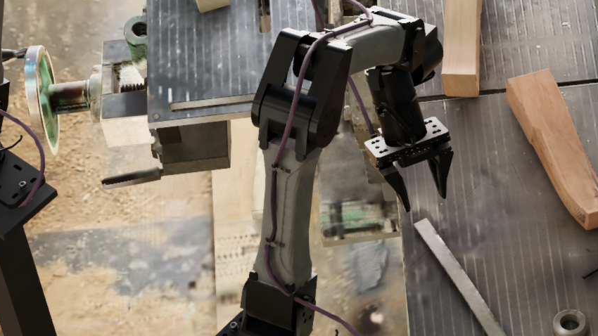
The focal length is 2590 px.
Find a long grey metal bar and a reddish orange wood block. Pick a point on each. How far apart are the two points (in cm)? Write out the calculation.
Long grey metal bar: pixel (451, 266), depth: about 342.7 cm
Reddish orange wood block: pixel (577, 172), depth: about 347.4 cm
Gap in the image plane: about 21.2 cm
Depth gap = 347.4 - 342.7 = 4.7 cm
Distance = sqrt(gap in the image plane^2 + depth gap^2) = sqrt(21.2^2 + 4.7^2) = 21.7 cm
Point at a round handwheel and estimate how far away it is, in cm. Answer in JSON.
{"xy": [45, 118], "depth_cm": 404.6}
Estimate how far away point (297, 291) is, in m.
3.199
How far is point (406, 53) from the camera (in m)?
3.301
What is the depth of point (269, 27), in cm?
396.7
